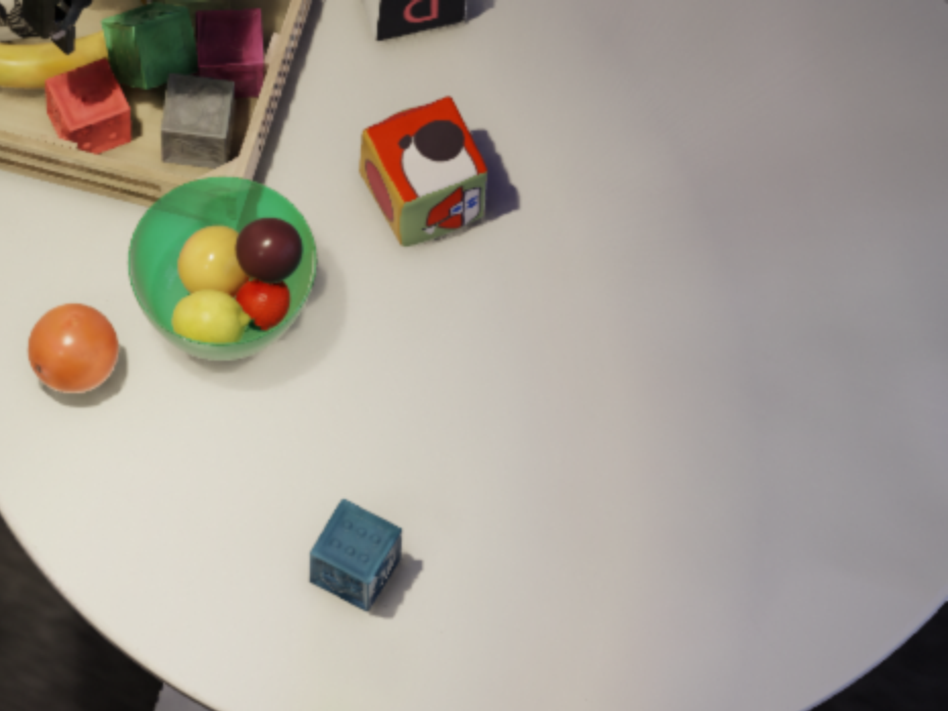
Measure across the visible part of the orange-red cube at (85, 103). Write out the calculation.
Real span ≈ 7.3 cm
Endpoints: (72, 69), (104, 150)
Span in pixels = √((104 - 72)² + (150 - 69)²) = 87 px
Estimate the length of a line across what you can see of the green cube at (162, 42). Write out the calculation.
Real span ≈ 7.3 cm
Endpoints: (108, 55), (193, 36)
Span in pixels = √((193 - 108)² + (55 - 36)²) = 87 px
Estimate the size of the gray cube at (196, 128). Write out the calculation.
Real span ≈ 7.5 cm
Endpoints: (192, 166), (203, 77)
Span in pixels = √((203 - 192)² + (166 - 77)²) = 90 px
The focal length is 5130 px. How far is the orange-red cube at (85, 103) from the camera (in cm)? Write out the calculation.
Depth = focal length × real span / span in pixels = 5130 × 7.3 / 87 = 430.4 cm
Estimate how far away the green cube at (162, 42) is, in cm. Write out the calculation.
Depth = focal length × real span / span in pixels = 5130 × 7.3 / 87 = 430.4 cm
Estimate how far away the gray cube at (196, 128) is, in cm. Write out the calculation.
Depth = focal length × real span / span in pixels = 5130 × 7.5 / 90 = 427.5 cm
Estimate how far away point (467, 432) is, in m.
4.066
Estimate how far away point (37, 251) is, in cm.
413.8
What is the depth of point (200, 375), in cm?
408.7
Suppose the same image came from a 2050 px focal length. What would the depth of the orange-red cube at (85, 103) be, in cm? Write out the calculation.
Depth = focal length × real span / span in pixels = 2050 × 7.3 / 87 = 172.0 cm
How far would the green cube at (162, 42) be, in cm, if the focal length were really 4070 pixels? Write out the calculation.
Depth = focal length × real span / span in pixels = 4070 × 7.3 / 87 = 341.5 cm
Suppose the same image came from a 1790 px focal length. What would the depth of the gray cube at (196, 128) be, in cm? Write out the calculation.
Depth = focal length × real span / span in pixels = 1790 × 7.5 / 90 = 149.2 cm
